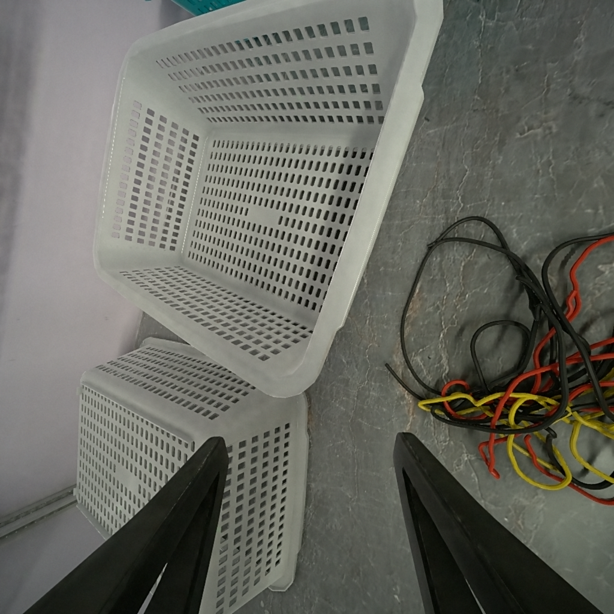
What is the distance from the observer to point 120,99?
29.4cm

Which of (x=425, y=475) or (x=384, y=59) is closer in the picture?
(x=425, y=475)

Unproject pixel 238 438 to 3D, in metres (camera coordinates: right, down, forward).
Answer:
(-0.064, 0.122, 0.238)

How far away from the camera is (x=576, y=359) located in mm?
155

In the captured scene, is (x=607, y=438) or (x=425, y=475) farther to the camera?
(x=607, y=438)

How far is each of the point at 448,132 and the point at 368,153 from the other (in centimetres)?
6.7

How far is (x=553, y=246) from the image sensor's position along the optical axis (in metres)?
0.185

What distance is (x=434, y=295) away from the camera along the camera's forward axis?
224mm

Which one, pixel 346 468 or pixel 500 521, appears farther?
pixel 346 468

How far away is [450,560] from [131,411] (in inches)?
12.21

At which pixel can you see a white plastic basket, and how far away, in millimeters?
(396,63), 172 millimeters

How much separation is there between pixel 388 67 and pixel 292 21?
0.075m

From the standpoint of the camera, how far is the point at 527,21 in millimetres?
192

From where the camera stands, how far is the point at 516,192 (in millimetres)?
195

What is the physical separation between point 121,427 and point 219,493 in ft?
0.958

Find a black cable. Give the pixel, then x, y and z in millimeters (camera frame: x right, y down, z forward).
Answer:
(536, 293), at (149, -9, 167)

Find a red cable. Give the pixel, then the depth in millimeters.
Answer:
(578,303), 171 millimeters

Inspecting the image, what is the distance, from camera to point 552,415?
15.6 centimetres

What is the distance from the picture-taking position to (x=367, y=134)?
24.4cm

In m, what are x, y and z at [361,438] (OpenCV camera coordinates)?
(0.055, 0.131, 0.257)

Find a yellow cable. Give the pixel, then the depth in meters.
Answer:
[573, 436], 0.164 meters
